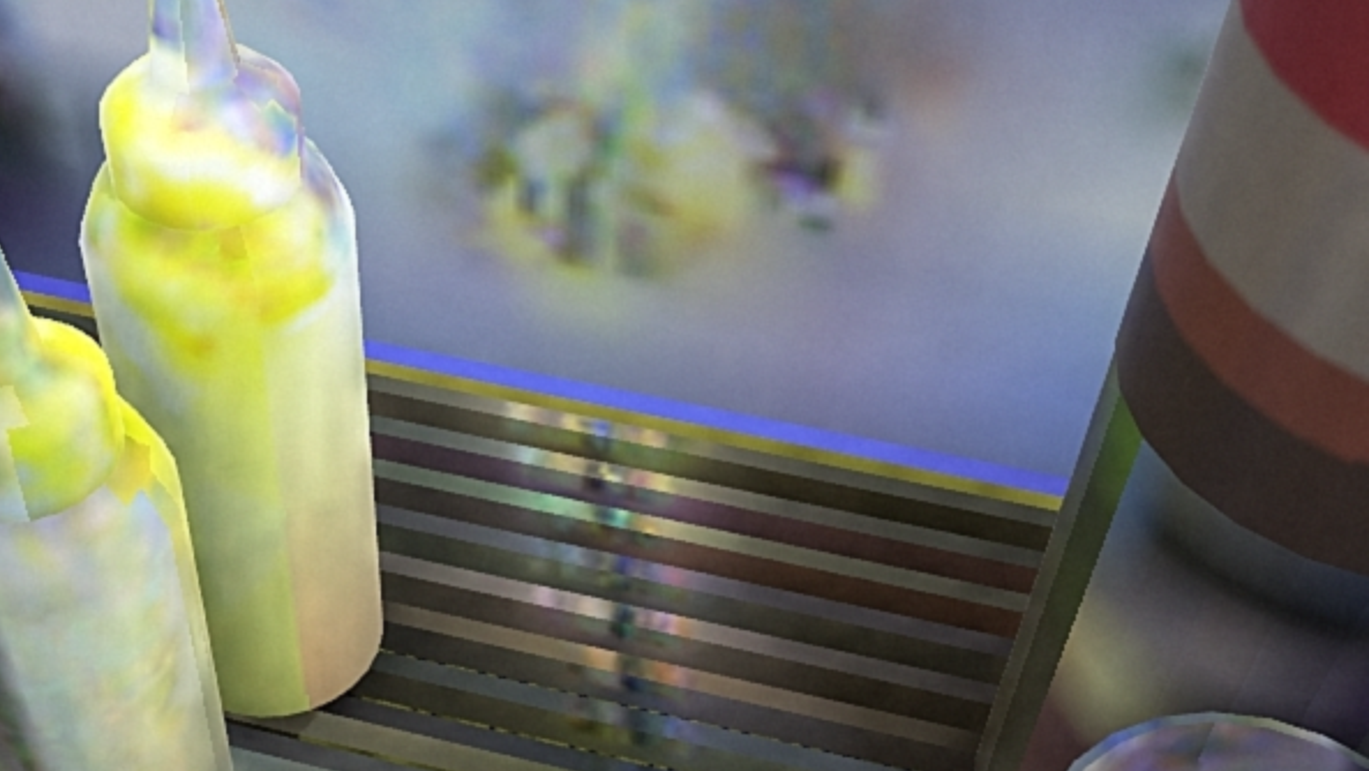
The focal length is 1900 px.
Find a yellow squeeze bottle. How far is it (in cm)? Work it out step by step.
Location: (262, 342)
Edge pixels: (97, 322), (357, 266)
Apparent size = sqrt((357 - 97)^2 + (322 - 266)^2) = 266 px
True size ≈ 5.0 cm
Depth = focal length * true size / apparent size = 1900 * 5.0 / 266 = 35.7 cm
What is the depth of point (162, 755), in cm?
37.1
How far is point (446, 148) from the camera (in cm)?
64.3
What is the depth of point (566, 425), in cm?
50.5
